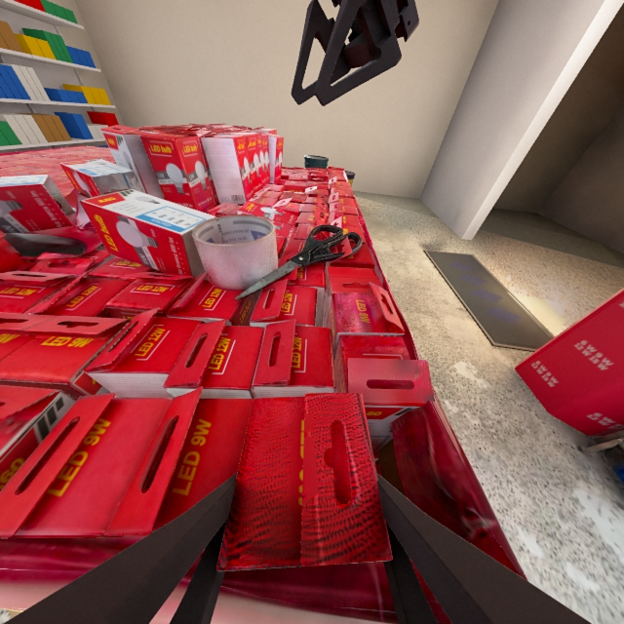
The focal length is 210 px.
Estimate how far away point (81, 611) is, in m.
0.035
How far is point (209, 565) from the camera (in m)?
0.070
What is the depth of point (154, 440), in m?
0.111
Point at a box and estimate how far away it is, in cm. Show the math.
Pixel: (288, 454)
Edge pixels: (236, 484), (377, 475)
Apparent size = √((377 − 236)² + (484 − 475)²) = 141 px
True size ≈ 5.8 cm
Distance from the camera = focal length × true size ÷ apparent size = 210 × 5.8 ÷ 141 = 8.6 cm
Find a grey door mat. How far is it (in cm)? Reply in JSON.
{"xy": [494, 338], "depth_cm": 154.1}
